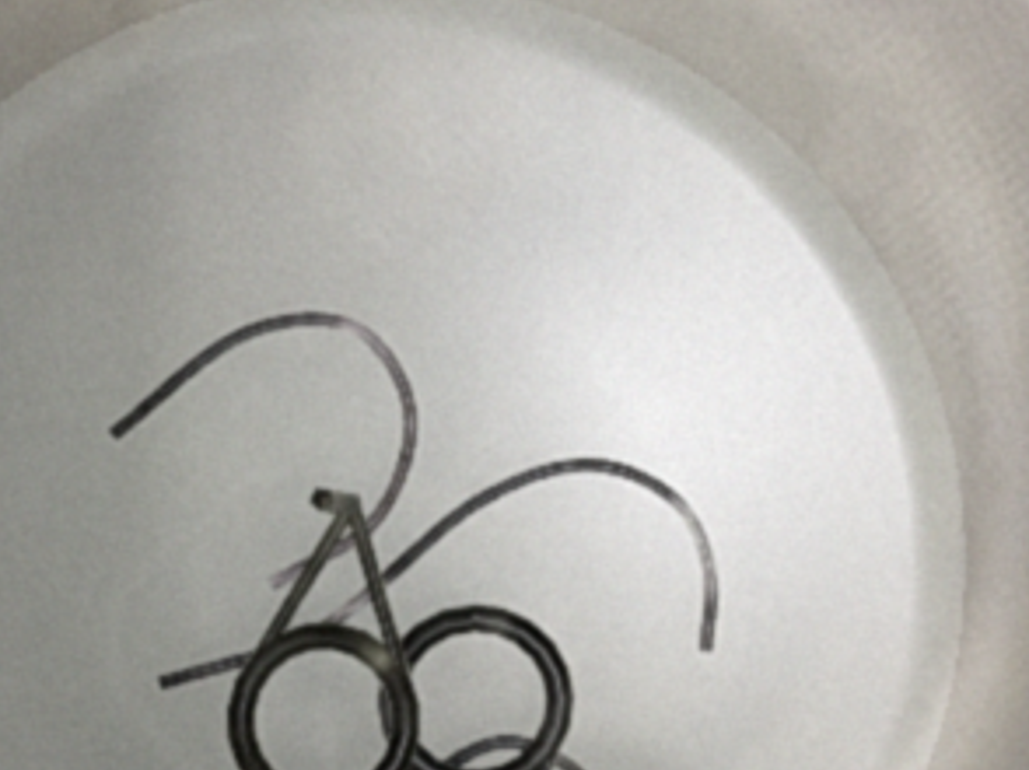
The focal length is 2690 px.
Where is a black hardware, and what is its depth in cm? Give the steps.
Position in the image: (295, 638)
Opposite edges: (266, 630), (415, 693)
Size in pixels = sqrt((415 - 266)^2 + (693 - 630)^2) = 162 px
Actual size ≈ 1.0 cm
Depth = focal length * actual size / size in pixels = 2690 * 1.0 / 162 = 16.6 cm
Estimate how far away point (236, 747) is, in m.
0.17
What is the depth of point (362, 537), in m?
0.17
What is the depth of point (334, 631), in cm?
16.8
